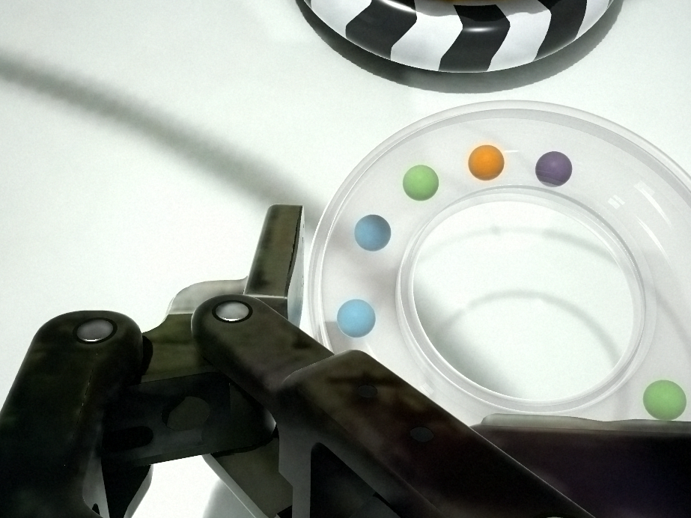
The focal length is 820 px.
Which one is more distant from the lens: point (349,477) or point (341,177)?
point (341,177)

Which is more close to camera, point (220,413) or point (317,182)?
point (220,413)

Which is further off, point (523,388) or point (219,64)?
point (219,64)

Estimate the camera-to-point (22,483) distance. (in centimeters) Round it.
9cm

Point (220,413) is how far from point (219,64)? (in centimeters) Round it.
15cm

